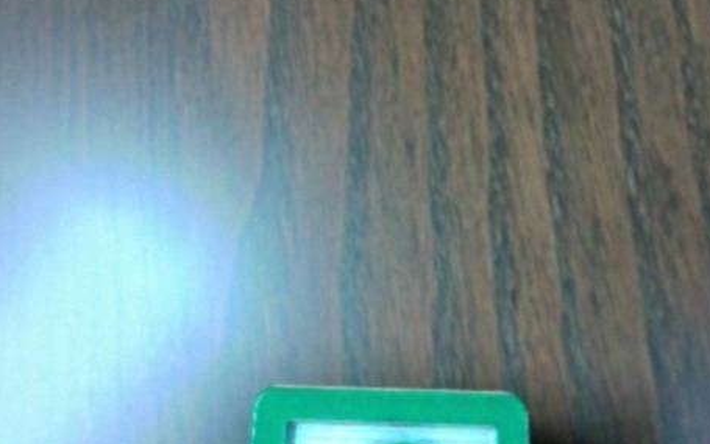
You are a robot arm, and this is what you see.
The z-distance from the camera to point (194, 253) is 0.12 meters.
The z-distance from the camera to point (11, 84) is 0.13 meters.
The z-distance from the camera to point (124, 67) is 0.13 meters.
The z-distance from the camera to point (394, 229) is 0.11 meters.
The z-distance from the camera to point (503, 98) is 0.12 meters.
The z-distance from the camera to point (525, 416) is 0.07 meters.
The vector from point (503, 98) to point (394, 229) has a length of 0.03 meters.
